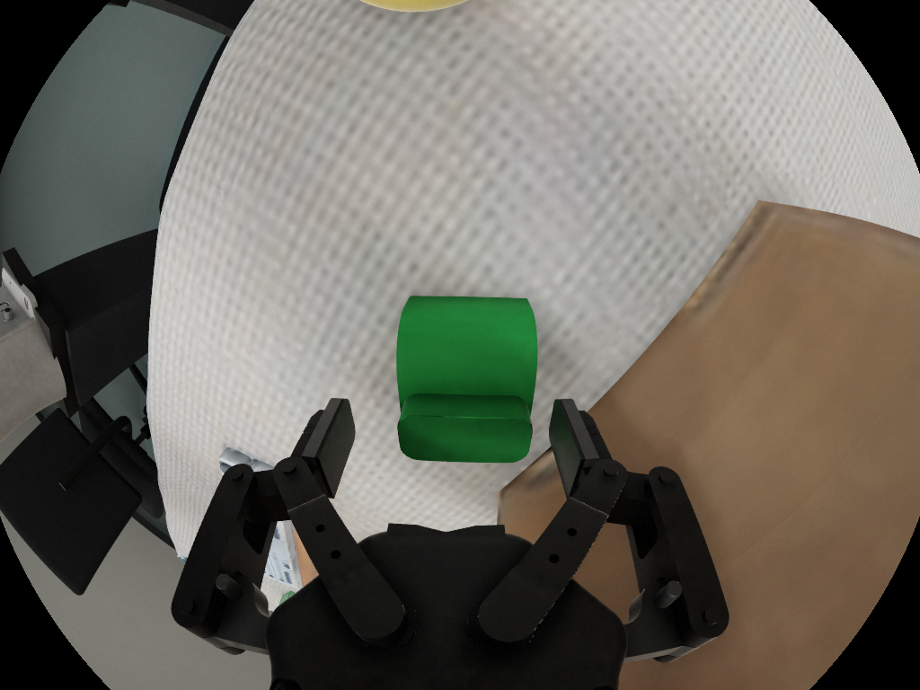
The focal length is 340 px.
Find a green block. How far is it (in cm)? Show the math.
Location: (477, 386)
Edges: (464, 462), (467, 296)
Apparent size = √((467 − 464)² + (462 − 296)²) = 166 px
Real size ≈ 8.0 cm
Distance = focal length × real size ÷ apparent size = 340 × 8.0 ÷ 166 = 16.4 cm
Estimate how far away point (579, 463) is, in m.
0.102
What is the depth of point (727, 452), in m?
0.101
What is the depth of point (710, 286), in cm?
15.2
